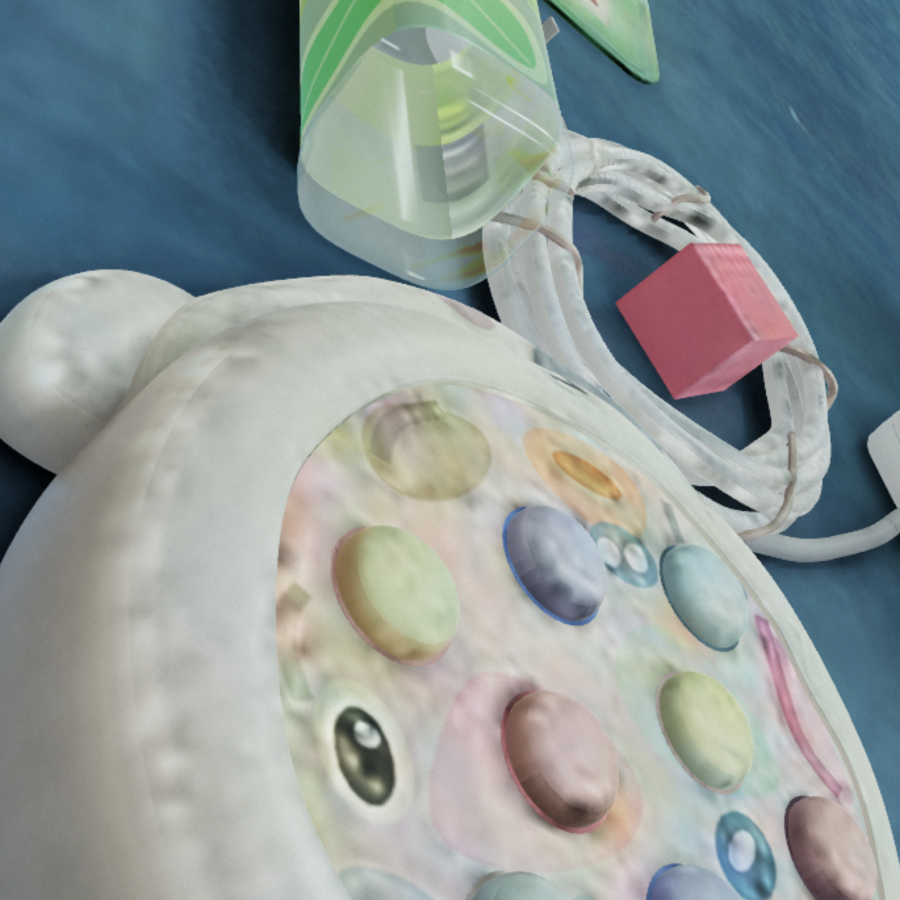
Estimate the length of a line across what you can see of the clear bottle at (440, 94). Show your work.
Physical span ≈ 6.3 cm
Edges: (300, 95), (555, 94)
Span in pixels = √((555 - 300)² + (95 - 94)²) = 255 px
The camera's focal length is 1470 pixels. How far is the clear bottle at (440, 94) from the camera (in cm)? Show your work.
Distance from the camera = focal length × physical span / span in pixels = 1470 × 6.3 / 255 = 36.3 cm
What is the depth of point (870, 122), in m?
0.837
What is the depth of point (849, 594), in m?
0.460
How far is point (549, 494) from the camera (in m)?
0.277
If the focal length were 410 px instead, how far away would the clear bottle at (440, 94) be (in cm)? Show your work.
Distance from the camera = focal length × physical span / span in pixels = 410 × 6.3 / 255 = 10.1 cm
